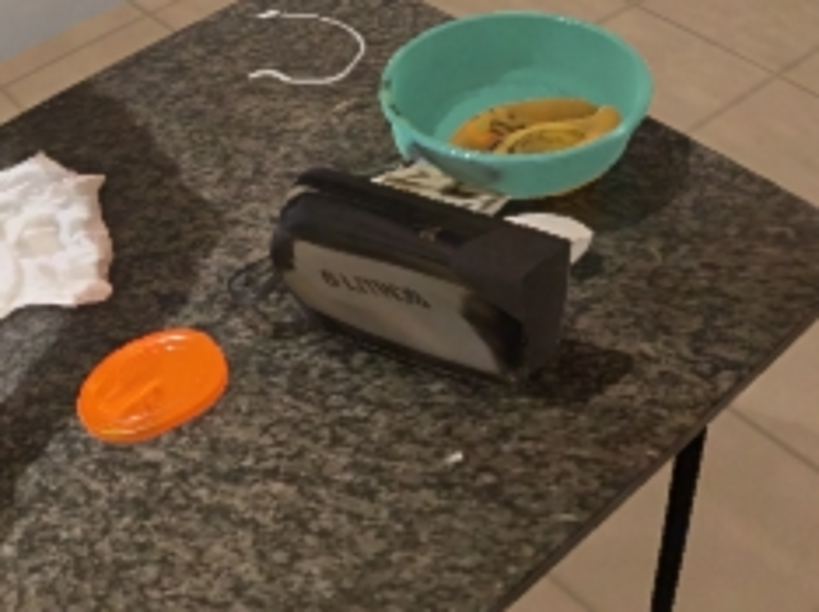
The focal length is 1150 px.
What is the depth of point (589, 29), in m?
1.146
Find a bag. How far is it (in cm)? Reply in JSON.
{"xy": [495, 278], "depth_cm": 83.9}
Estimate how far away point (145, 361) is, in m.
0.927
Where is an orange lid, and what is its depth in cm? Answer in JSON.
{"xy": [183, 368], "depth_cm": 92.3}
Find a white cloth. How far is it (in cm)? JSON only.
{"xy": [43, 250], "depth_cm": 101.1}
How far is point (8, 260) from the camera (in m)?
1.006
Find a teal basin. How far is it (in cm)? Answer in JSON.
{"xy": [460, 54], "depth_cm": 118.7}
